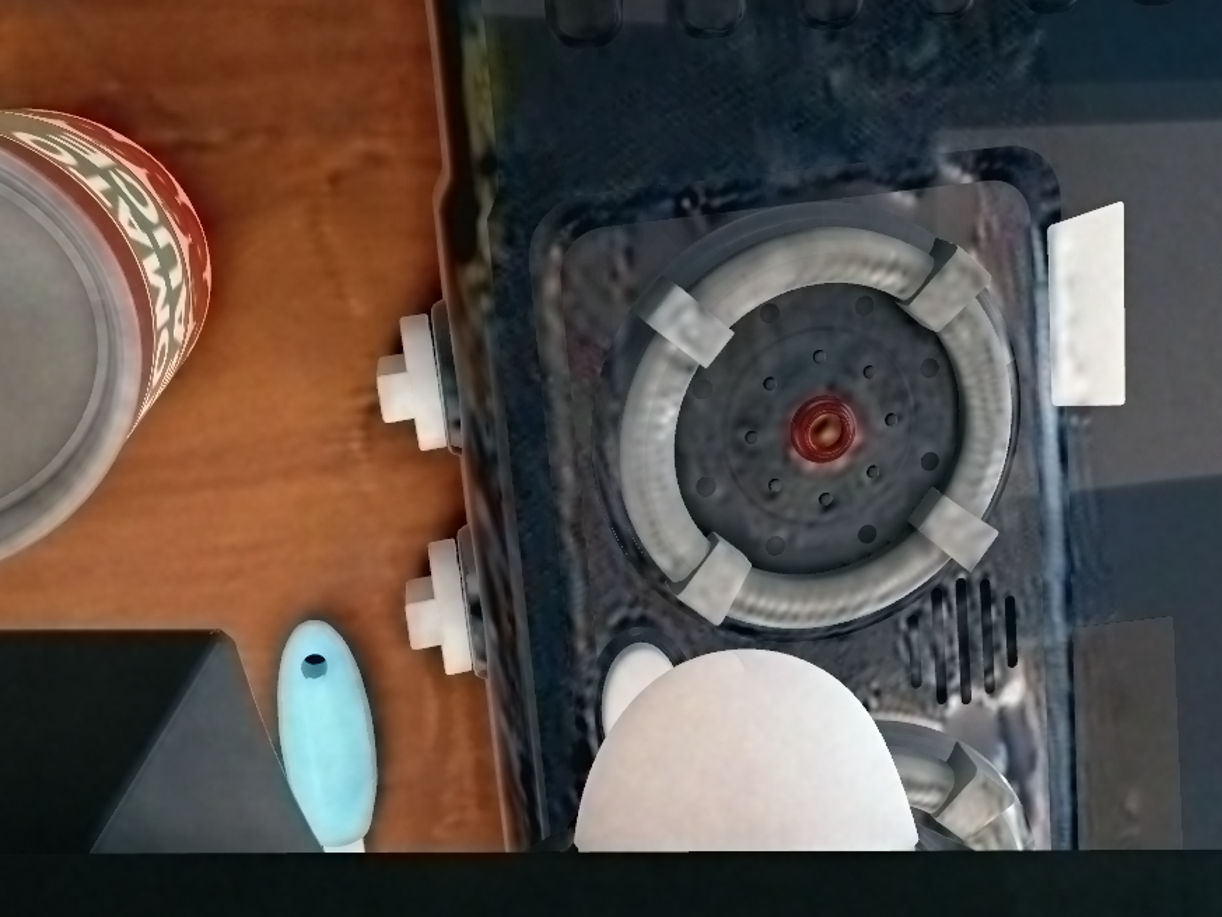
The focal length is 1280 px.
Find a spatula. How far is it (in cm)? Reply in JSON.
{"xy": [322, 713], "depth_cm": 26.9}
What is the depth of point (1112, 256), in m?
0.265
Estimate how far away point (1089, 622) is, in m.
0.278
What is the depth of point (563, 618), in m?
0.246
